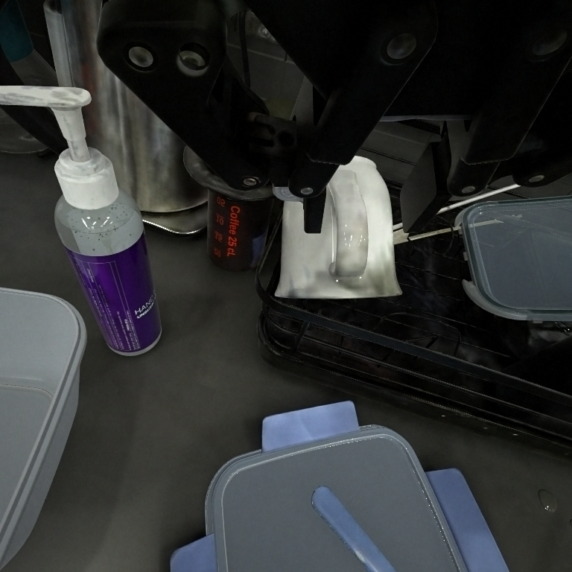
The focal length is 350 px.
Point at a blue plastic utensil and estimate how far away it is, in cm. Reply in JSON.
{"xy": [365, 553], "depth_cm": 23.5}
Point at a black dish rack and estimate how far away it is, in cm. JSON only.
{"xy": [267, 297], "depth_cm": 21.9}
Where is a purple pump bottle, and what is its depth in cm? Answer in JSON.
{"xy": [93, 194], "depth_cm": 18.3}
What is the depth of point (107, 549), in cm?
22.7
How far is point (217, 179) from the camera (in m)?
0.286
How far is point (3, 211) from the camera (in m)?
0.375
